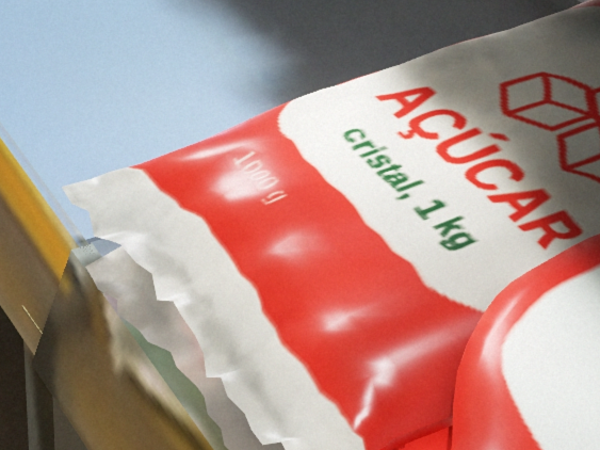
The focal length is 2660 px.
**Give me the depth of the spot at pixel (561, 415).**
I'd estimate 69 cm.

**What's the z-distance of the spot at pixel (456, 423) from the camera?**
I'd say 70 cm.

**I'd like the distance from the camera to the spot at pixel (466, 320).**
That's 73 cm.

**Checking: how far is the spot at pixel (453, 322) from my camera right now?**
I'd estimate 73 cm.

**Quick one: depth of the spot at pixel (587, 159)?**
It's 79 cm away.

